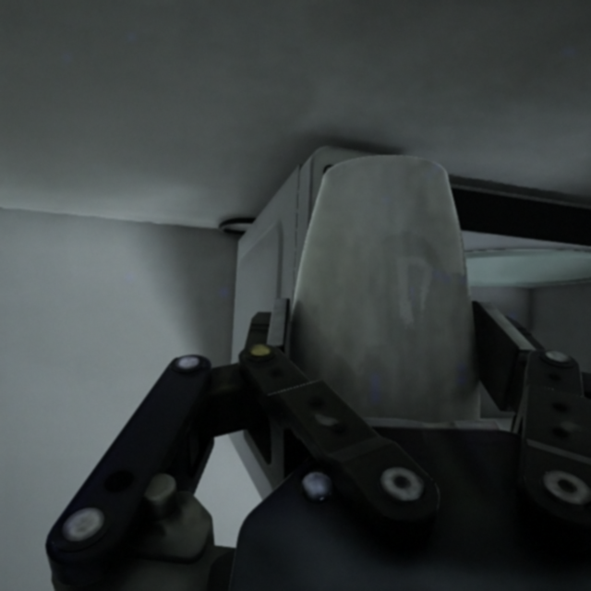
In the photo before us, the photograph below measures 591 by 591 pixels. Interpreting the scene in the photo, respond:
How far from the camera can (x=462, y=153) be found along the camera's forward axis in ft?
0.964

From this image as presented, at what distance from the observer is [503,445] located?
86mm

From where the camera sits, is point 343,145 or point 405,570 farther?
point 343,145

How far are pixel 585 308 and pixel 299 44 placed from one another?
1.615 feet

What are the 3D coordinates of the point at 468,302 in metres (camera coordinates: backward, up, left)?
(-0.144, -0.002, -0.058)

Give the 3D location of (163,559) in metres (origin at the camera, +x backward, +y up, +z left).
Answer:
(-0.071, -0.043, 0.022)

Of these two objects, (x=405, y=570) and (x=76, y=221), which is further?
(x=76, y=221)

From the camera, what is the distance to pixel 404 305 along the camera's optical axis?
5.16 inches

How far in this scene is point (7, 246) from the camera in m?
0.483

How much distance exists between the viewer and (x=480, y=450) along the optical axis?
85 millimetres

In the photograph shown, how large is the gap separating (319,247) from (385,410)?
5.7 cm

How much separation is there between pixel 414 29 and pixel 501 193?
18.4cm

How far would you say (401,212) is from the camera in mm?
137

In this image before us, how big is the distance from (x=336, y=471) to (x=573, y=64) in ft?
0.703

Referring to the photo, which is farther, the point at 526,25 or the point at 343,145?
the point at 343,145

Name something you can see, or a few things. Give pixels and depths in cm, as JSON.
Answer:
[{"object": "glass turntable plate", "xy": [521, 272], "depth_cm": 44.8}]

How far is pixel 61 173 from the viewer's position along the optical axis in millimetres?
364

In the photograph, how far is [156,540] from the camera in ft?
0.240
